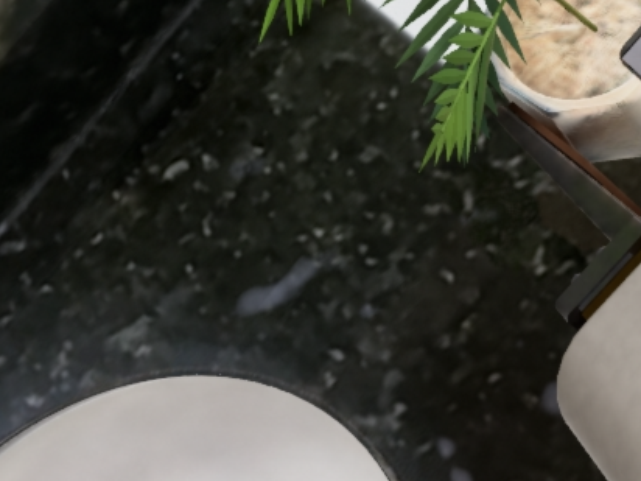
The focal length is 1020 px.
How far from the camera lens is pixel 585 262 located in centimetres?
42.6

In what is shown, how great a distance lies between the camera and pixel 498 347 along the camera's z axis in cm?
43.2

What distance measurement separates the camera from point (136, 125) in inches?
19.13

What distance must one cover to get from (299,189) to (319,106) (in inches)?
1.53

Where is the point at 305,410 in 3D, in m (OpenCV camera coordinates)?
(-0.007, 0.088, 0.536)

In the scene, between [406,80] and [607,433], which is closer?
[607,433]

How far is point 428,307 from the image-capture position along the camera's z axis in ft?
1.448

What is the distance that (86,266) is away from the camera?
48.4 centimetres

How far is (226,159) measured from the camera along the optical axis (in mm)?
472

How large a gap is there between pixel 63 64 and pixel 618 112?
0.876 ft

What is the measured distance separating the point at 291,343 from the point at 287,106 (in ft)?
0.353

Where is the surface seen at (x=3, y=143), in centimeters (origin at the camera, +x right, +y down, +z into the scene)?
(-13.8, -4.2, 45.4)

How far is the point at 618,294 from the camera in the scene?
201mm

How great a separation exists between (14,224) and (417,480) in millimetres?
224

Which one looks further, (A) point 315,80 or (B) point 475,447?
(A) point 315,80

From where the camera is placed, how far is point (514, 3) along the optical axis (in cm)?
24.8

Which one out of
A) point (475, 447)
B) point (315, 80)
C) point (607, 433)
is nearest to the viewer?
point (607, 433)

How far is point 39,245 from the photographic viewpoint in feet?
1.612

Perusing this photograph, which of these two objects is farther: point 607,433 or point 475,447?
point 475,447

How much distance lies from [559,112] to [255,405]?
321 millimetres

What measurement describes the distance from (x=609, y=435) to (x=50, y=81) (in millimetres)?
328

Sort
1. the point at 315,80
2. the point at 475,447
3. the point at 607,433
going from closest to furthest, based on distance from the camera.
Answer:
the point at 607,433 < the point at 475,447 < the point at 315,80

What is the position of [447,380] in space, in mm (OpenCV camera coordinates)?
(54, 60, 436)
